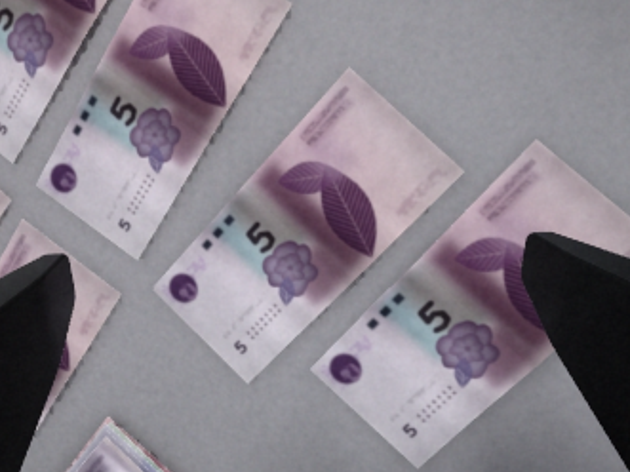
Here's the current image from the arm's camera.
Which horizontal and vertical shift centers the end effector on the purple banknote seen at (410, 343)? Roughly is fine.
Answer:
right: 6 cm, then down: 10 cm
How far to the left or right of where the gripper is pointing is pixel (490, 179)? Roughly is fine.
Answer:
right: 9 cm
To center pixel (244, 413) on the gripper's axis, what sideways and vertical motion is required? Roughly is fine.
Answer:
left: 1 cm, then down: 15 cm
how far do I still have to push forward to be even with the purple banknote seen at (410, 343)
Roughly is fine.
Answer:
about 10 cm
Please report the left/right offset of pixel (474, 267) from the gripper. Roughly is fine.
Answer:
right: 8 cm
